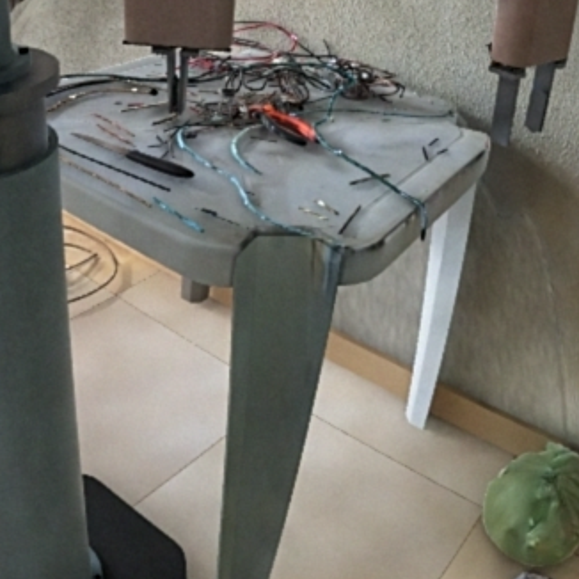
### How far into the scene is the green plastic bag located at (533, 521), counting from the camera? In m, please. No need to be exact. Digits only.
1.2

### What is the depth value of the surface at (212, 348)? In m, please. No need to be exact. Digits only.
1.6

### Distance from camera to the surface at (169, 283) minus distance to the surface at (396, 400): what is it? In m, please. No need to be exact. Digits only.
0.3

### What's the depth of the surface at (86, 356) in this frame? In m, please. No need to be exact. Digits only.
1.5

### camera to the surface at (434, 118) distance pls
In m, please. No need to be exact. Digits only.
1.1

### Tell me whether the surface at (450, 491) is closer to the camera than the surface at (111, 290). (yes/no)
Yes

